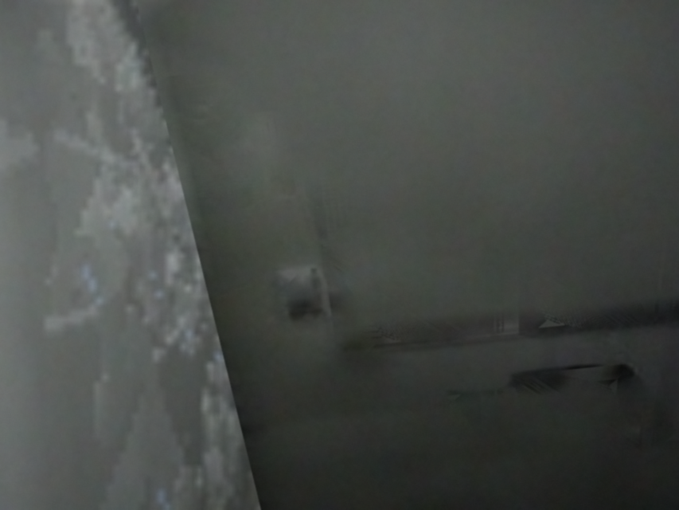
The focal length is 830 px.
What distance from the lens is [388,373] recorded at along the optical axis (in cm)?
208.2

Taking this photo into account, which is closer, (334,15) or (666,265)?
(334,15)

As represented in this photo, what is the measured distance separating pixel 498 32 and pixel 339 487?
1318mm

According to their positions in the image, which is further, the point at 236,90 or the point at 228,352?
the point at 228,352

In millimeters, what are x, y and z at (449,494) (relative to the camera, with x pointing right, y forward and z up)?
(308, 2335, -671)

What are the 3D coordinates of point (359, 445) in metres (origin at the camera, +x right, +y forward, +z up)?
(0.053, 2.221, -0.509)

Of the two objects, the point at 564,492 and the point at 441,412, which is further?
the point at 564,492

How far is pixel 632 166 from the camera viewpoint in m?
1.776

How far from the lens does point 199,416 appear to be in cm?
171.6

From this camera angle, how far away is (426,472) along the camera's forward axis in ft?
7.495

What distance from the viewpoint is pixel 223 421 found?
1953 millimetres

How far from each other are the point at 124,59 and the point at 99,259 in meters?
0.422

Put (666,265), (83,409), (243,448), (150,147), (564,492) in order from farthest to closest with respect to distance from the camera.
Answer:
(564,492) → (243,448) → (666,265) → (150,147) → (83,409)

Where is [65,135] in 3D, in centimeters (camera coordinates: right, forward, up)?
(-36.6, 111.2, 15.9)

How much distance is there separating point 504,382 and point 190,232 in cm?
88.1

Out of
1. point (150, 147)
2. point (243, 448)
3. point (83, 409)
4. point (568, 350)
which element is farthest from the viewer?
point (243, 448)

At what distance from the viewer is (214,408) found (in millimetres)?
1872

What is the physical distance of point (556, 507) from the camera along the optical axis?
237.5 cm

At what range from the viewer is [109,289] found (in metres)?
1.226

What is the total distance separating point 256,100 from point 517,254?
0.688m

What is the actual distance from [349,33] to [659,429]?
53.65 inches

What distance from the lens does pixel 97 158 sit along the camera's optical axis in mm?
1235

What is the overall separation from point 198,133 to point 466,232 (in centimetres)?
62.4
